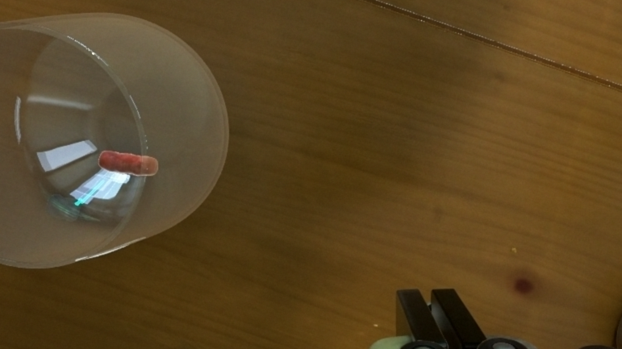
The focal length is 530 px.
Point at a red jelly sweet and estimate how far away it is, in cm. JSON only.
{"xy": [118, 159], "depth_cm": 23.7}
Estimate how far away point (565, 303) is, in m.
0.273
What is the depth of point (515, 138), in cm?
25.6
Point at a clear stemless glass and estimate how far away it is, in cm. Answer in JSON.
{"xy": [14, 130], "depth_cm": 21.8}
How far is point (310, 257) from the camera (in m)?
0.268
